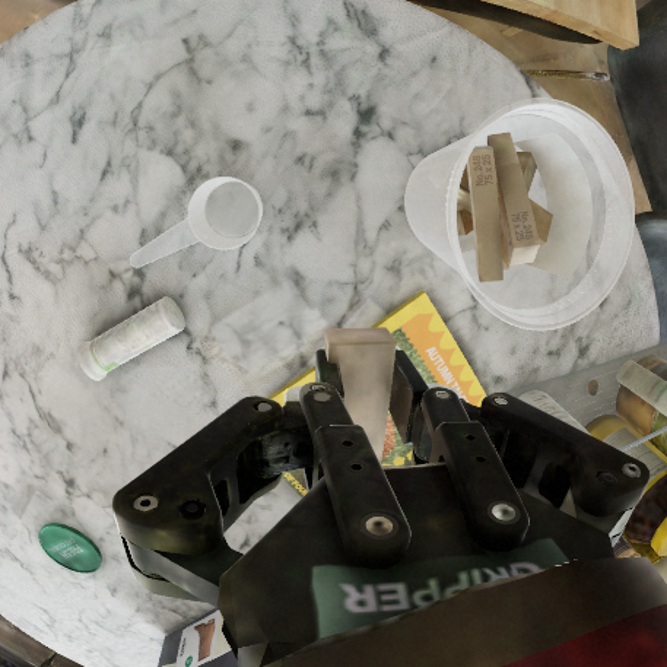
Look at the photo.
Which is more close to camera, the small translucent measuring cup at (218, 225) or the green lid at (60, 542)?
The small translucent measuring cup.

The surface at (622, 32) and the surface at (168, 569): which one is nearer to the camera?
The surface at (168, 569).

What's the distance to the surface at (365, 209) from the camera position?
31 centimetres.

Quick check: how far is the green lid at (60, 542) from the surface at (623, 540)?
58 centimetres.

